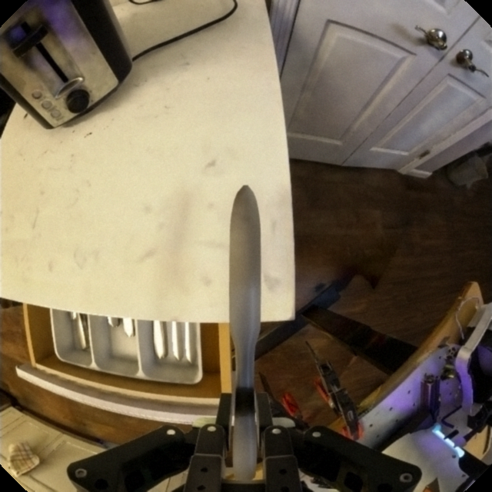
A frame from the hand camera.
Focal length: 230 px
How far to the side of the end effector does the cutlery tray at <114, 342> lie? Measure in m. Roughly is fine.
left 0.24
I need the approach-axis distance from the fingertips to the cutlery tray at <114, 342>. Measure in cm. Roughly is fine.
22
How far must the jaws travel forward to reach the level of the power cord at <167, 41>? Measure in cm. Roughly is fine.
6
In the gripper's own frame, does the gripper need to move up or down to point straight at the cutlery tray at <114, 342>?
down
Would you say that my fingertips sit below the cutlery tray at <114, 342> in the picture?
yes
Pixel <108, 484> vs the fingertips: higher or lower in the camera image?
lower
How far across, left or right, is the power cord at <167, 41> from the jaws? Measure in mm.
left 112
